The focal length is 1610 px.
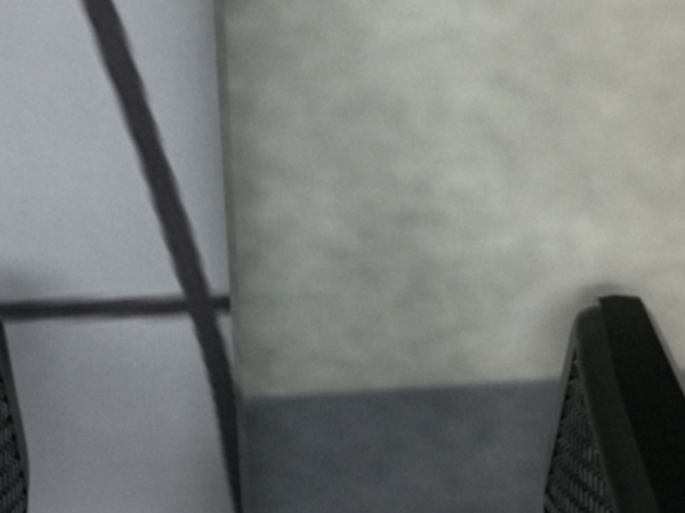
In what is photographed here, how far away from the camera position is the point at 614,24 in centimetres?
11.0

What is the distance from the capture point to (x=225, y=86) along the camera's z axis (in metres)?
0.118

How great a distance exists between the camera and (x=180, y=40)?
0.399ft

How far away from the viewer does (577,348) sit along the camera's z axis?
0.385ft

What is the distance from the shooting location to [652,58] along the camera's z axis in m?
0.112

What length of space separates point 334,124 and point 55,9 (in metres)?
0.023

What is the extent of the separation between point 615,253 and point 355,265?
21 mm

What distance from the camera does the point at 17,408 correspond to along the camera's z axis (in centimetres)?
12.6

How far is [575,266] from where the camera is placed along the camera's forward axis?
0.417 ft

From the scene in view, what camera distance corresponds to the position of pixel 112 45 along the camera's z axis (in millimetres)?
123

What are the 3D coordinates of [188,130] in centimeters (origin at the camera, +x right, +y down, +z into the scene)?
(-1.2, -1.0, 12.8)

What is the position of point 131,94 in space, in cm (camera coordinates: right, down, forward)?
(-1.7, -1.3, 12.6)

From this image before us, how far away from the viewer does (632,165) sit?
0.119 metres

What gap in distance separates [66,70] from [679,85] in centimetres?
4.7

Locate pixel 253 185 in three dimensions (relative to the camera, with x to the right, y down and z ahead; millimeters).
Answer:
(-7, -6, 124)

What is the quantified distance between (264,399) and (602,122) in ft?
0.143
